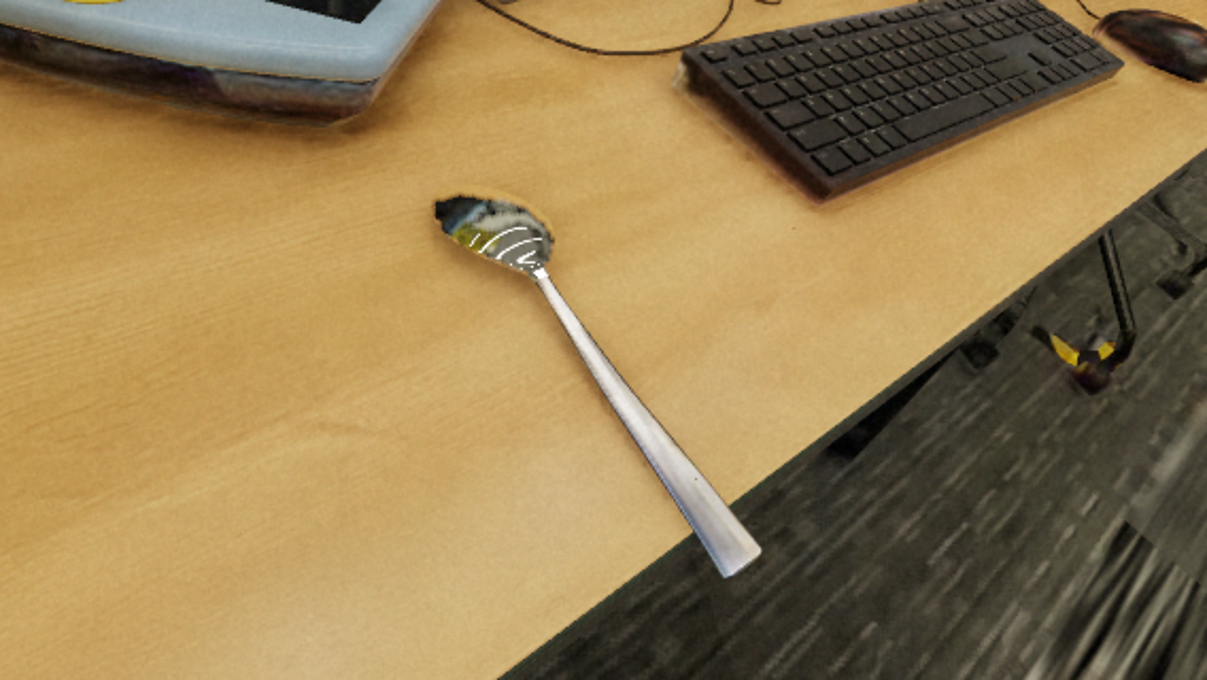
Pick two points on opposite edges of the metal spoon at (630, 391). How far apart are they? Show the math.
True size ≈ 18.7 cm
Edges: (461, 183), (760, 552)
Size in the image = √((760 − 461)² + (552 − 183)²) = 475 px
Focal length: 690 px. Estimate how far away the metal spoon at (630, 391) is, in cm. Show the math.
Distance from the camera = focal length × true size / size in the image = 690 × 18.7 / 475 = 27.2 cm
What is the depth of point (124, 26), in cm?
26.4
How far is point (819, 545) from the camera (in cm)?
103.3
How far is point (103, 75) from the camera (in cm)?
28.7
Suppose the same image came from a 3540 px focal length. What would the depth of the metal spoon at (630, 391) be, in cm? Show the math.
Distance from the camera = focal length × true size / size in the image = 3540 × 18.7 / 475 = 139.4 cm
